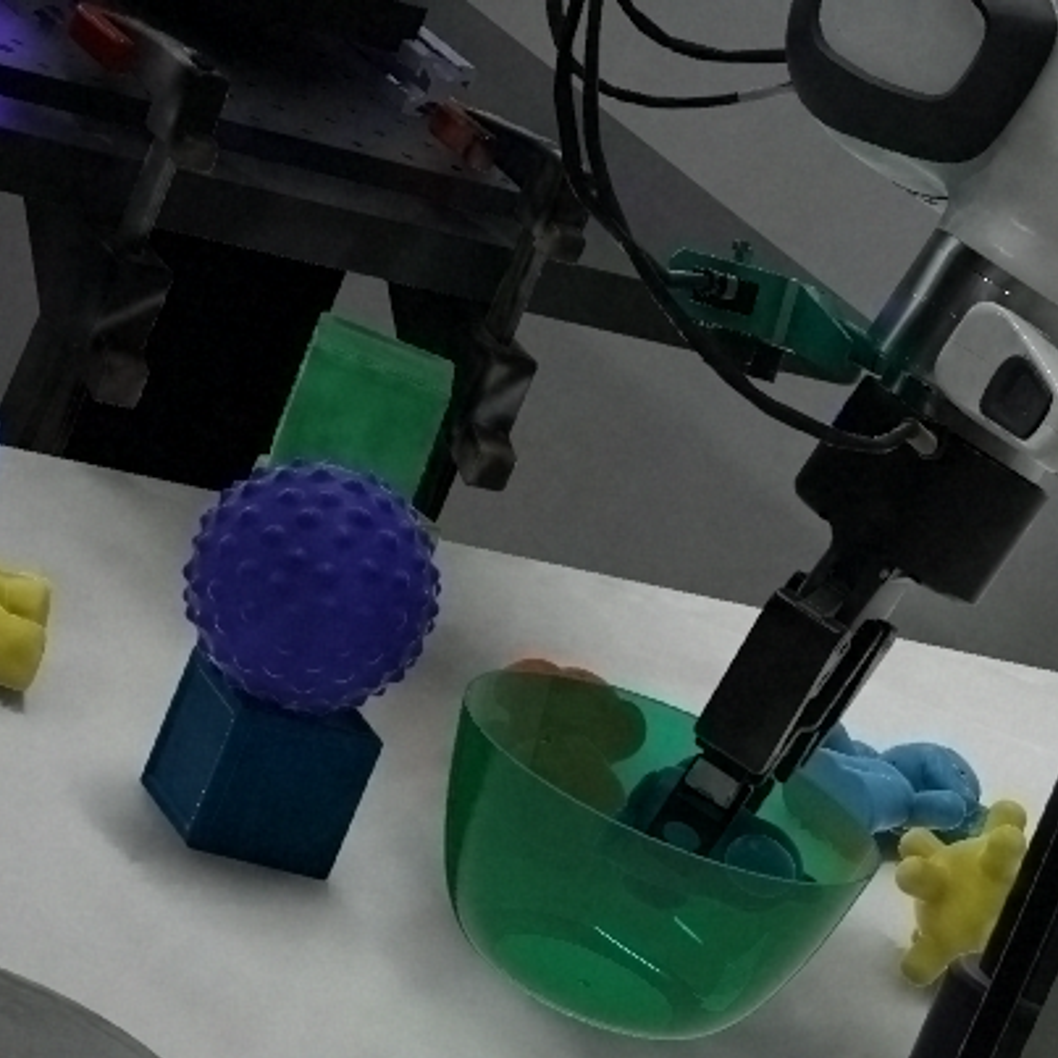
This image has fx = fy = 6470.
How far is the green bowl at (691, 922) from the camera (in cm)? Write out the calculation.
Physical size ≈ 13.5 cm
Edge pixels: (449, 770), (808, 958)
Size in the image = √((808 − 449)² + (958 − 770)²) = 405 px
Distance = focal length × physical size ÷ size in the image = 6470 × 13.5 ÷ 405 = 215.7 cm
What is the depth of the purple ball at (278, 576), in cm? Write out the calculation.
Physical size ≈ 8.6 cm
Edge pixels: (191, 545), (432, 631)
Size in the image = √((432 − 191)² + (631 − 545)²) = 256 px
Distance = focal length × physical size ÷ size in the image = 6470 × 8.6 ÷ 256 = 217.4 cm
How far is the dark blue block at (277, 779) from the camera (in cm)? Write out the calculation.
Physical size ≈ 7.5 cm
Edge pixels: (157, 734), (356, 809)
Size in the image = √((356 − 157)² + (809 − 734)²) = 213 px
Distance = focal length × physical size ÷ size in the image = 6470 × 7.5 ÷ 213 = 227.8 cm
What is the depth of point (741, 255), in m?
2.123
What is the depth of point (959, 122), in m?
2.136
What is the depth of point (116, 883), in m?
2.114
